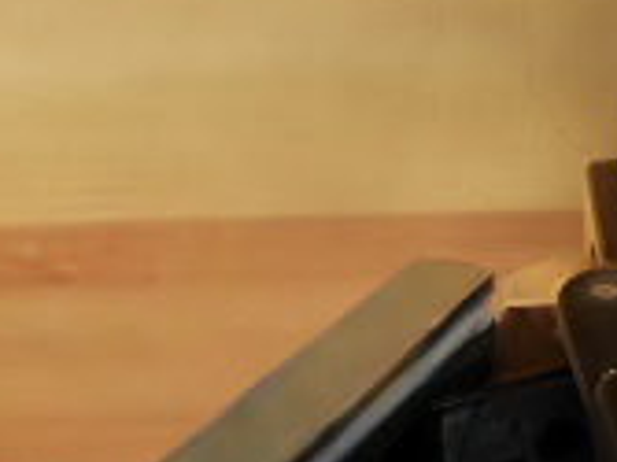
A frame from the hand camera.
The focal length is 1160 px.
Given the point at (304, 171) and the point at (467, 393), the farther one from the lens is the point at (304, 171).
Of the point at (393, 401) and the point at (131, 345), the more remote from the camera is the point at (131, 345).
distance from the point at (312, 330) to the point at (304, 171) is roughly 1.4 inches
